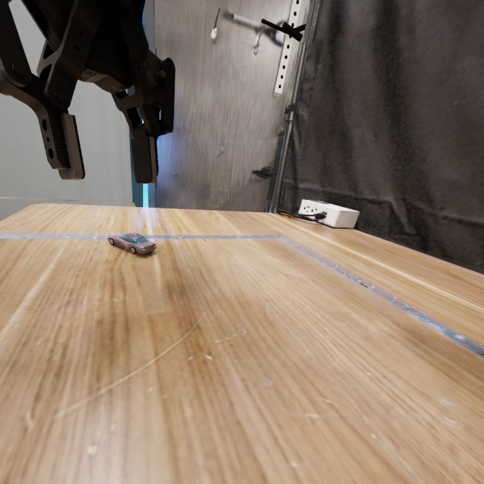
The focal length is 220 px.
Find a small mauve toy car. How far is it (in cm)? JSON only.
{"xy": [131, 242], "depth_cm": 28.3}
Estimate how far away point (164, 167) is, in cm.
159.5
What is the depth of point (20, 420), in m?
0.10
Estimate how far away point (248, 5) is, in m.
1.36
